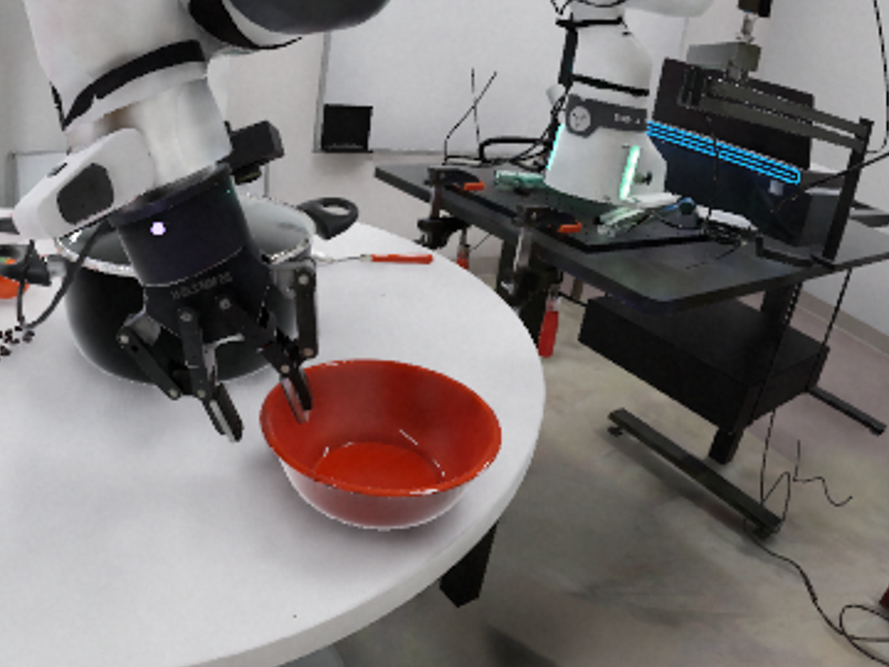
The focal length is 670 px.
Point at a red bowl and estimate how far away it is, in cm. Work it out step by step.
Position in the image: (408, 473)
Endpoints: (267, 443), (500, 443)
Span in pixels = 500 - 267 = 233 px
Actual span ~ 15.1 cm
Depth = focal length * actual span / span in pixels = 670 * 15.1 / 233 = 43.4 cm
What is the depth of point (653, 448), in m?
1.852
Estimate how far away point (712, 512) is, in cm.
166.7
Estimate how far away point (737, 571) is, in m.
1.460
